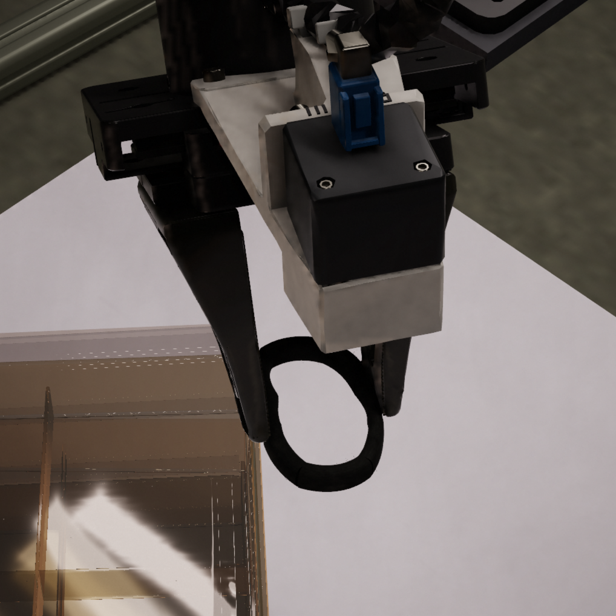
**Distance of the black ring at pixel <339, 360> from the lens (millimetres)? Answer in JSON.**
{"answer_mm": 530}

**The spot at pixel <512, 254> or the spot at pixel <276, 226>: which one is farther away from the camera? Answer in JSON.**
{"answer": "spot at pixel <512, 254>"}

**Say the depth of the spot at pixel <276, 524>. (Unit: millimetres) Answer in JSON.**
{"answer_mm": 674}

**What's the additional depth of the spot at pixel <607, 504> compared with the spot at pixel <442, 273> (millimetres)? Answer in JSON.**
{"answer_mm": 277}

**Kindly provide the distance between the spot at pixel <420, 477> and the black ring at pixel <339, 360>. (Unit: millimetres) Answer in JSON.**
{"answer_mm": 169}

